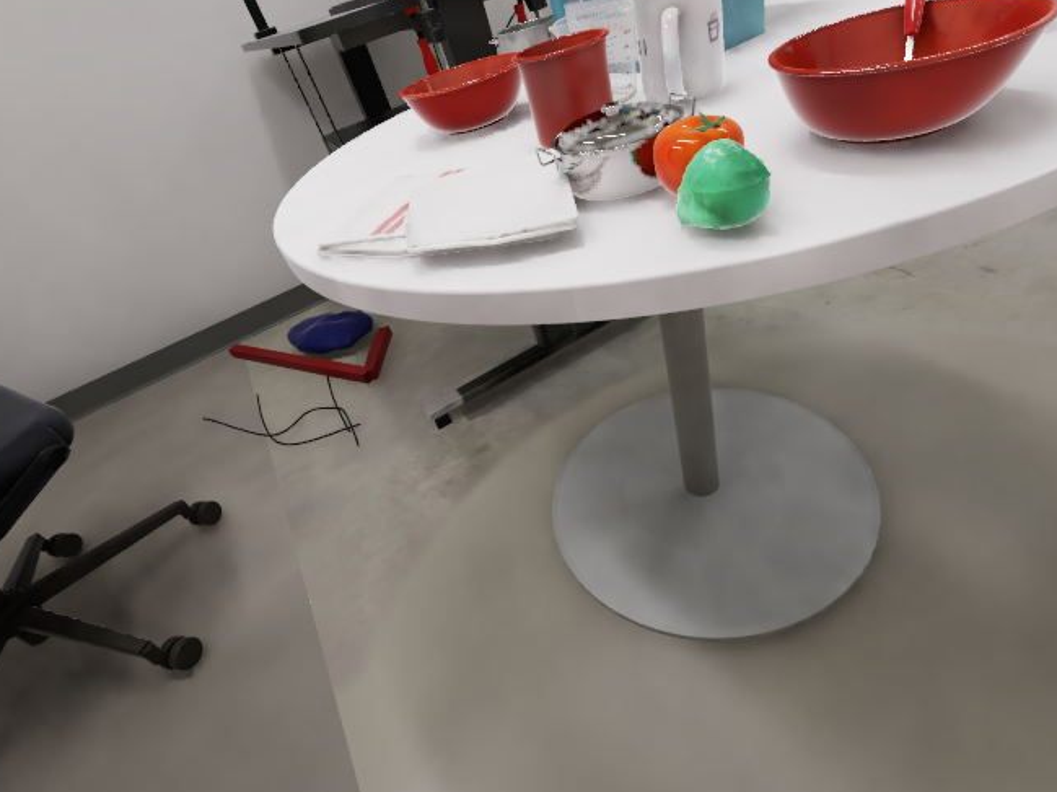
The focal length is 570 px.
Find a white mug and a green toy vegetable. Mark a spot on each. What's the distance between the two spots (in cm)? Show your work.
White mug: at (668, 52), depth ~ 49.8 cm
Green toy vegetable: at (717, 186), depth ~ 31.0 cm
Gap across the image ~ 18.9 cm
Depth gap = 49.8 - 31.0 = 18.8 cm
Distance = sqrt(gap across the image**2 + depth gap**2) = sqrt(18.9**2 + 18.8**2) = 26.7 cm
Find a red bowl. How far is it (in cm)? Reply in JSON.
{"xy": [824, 79], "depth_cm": 34.6}
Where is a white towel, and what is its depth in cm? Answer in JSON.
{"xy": [406, 207], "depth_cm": 49.0}
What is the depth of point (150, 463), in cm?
168.7
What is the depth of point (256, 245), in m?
2.081
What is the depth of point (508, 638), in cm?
97.6
